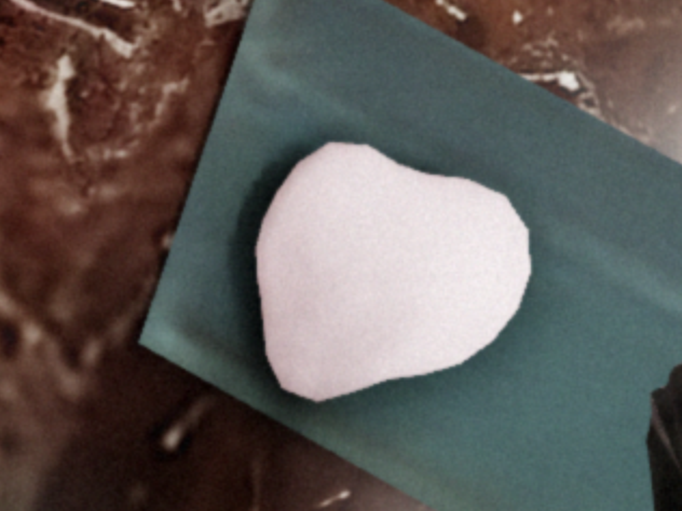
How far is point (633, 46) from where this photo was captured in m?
0.20

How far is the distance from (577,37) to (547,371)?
7.7cm

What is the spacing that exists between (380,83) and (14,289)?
95 mm

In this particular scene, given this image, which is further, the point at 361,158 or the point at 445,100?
the point at 445,100

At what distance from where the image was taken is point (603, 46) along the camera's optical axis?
0.652ft

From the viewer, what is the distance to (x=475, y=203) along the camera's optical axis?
0.17 m

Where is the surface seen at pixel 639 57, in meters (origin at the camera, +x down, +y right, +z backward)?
(-0.046, 0.068, -0.200)

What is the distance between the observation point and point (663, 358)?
0.637 feet

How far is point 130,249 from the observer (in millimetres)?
186

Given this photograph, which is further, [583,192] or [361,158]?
[583,192]

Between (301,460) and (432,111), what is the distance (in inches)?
3.33

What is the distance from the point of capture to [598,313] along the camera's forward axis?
19.3cm

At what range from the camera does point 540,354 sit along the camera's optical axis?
191mm

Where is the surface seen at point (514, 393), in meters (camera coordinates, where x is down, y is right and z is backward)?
(0.031, 0.039, -0.191)

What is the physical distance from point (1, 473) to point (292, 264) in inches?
3.27

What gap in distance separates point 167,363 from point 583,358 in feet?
0.31

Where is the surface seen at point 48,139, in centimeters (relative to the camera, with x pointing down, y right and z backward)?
(-2.6, -6.7, -18.5)

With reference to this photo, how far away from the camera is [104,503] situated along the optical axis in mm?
184

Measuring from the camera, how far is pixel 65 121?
0.610ft

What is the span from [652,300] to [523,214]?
1.39 inches
